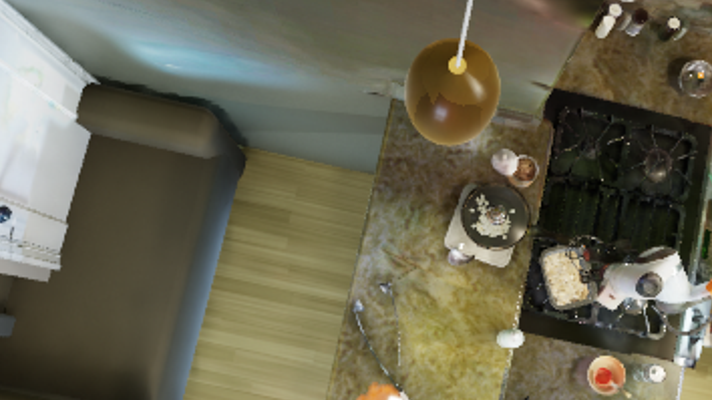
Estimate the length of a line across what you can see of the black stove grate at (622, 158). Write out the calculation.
Real size ~ 22.8 cm
Edge pixels: (616, 188), (631, 121)
Size in the image = sqrt((631 - 616)**2 + (188 - 121)**2) = 69 px
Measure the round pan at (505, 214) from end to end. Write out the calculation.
Real size ~ 18.9 cm
Edge pixels: (495, 183), (495, 248)
Size in the image = 248 - 183 = 65 px
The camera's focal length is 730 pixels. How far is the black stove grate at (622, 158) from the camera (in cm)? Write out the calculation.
Distance = focal length * real size / size in the image = 730 * 22.8 / 69 = 241.2 cm
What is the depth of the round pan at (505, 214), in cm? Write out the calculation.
Distance = focal length * real size / size in the image = 730 * 18.9 / 65 = 212.3 cm
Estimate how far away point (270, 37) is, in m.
1.903
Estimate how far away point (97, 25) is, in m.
2.082
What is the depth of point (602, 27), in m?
2.329
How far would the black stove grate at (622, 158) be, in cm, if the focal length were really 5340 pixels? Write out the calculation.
Distance = focal length * real size / size in the image = 5340 * 22.8 / 69 = 1764.5 cm
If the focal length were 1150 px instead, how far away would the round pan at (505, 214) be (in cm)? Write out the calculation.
Distance = focal length * real size / size in the image = 1150 * 18.9 / 65 = 334.4 cm
